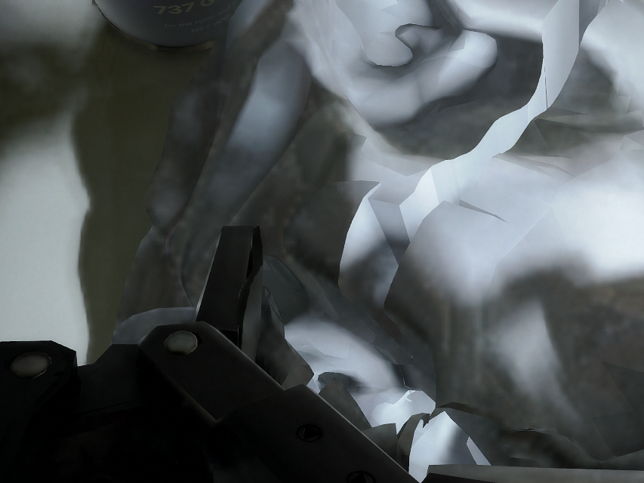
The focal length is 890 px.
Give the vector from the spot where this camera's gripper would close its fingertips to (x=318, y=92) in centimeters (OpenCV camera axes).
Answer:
(-3.0, -3.6, 2.3)

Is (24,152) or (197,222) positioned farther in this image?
(24,152)

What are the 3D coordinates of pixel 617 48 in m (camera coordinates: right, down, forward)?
(0.065, -0.043, 0.194)

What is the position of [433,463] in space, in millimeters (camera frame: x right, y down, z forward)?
(25, 50, 200)

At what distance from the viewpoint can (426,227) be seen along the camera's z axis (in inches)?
5.56

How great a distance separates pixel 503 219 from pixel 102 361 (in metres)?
0.065

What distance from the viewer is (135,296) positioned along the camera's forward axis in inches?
11.66

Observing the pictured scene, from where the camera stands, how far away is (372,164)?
153mm

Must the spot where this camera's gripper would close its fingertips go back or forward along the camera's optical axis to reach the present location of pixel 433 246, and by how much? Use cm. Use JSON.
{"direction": "back", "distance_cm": 3.3}

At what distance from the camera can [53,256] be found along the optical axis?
382 mm

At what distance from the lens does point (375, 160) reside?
0.505ft

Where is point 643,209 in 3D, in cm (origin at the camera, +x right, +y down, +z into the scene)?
(5.5, -0.5, 15.0)

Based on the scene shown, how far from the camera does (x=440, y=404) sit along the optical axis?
0.397 feet

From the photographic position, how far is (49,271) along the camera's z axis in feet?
1.248

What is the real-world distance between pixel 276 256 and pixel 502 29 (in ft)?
0.232

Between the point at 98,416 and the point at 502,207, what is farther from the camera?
the point at 502,207

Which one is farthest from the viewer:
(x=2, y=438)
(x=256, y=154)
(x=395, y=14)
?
(x=395, y=14)

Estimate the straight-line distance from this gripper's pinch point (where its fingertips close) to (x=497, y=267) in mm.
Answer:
35

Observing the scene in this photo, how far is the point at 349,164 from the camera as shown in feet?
0.510

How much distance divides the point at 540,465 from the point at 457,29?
0.141 m

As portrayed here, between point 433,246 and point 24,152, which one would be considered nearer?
point 433,246

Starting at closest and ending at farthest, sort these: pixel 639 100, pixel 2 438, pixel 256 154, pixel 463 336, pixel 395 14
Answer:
pixel 2 438, pixel 463 336, pixel 639 100, pixel 256 154, pixel 395 14

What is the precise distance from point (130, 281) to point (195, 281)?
0.101 meters

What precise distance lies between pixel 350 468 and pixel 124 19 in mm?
336

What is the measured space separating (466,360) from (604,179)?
0.047 m

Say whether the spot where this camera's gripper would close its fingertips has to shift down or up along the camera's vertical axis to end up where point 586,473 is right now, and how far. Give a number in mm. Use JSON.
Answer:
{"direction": "down", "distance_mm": 23}

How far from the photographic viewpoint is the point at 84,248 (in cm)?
38.3
